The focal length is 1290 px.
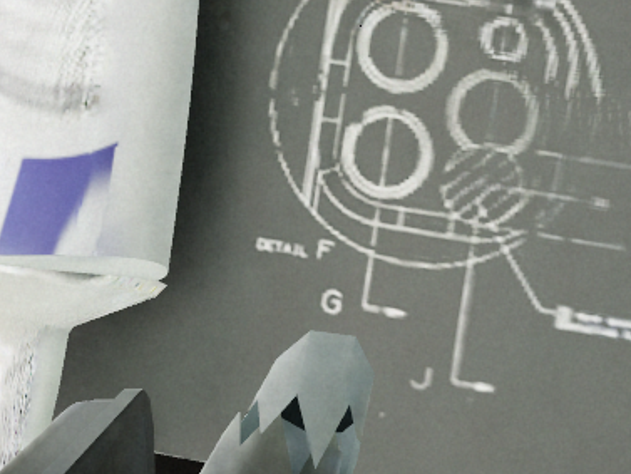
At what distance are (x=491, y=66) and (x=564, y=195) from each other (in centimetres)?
2.3

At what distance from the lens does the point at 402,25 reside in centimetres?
20.1

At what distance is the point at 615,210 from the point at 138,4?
0.252ft

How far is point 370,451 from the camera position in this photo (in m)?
0.205

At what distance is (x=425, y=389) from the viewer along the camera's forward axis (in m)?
0.203

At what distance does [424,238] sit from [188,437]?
5.0 centimetres

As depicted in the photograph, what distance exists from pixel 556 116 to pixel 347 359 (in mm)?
170

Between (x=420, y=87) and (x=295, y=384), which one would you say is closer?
(x=295, y=384)

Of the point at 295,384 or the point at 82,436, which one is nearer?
the point at 295,384

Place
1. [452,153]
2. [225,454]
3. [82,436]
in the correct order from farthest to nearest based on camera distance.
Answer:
[452,153] → [82,436] → [225,454]

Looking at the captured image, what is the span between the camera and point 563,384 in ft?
0.649

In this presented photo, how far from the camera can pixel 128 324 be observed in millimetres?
213

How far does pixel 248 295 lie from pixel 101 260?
3.5 cm

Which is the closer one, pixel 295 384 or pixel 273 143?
pixel 295 384

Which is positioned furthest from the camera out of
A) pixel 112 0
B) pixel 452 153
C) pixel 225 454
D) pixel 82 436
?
pixel 452 153

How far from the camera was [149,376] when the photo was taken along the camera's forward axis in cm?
21.3

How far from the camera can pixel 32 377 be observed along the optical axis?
18.3cm

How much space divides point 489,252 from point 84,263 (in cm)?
6.1

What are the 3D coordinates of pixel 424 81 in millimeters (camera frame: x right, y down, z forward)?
(17, -24, 201)

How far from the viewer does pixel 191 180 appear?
21.0 cm

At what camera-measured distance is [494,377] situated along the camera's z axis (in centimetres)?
20.0

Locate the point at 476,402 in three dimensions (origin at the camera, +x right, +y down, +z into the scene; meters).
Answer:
(0.025, 0.026, 0.201)

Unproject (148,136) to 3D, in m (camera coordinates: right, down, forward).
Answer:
(-0.023, -0.014, 0.182)
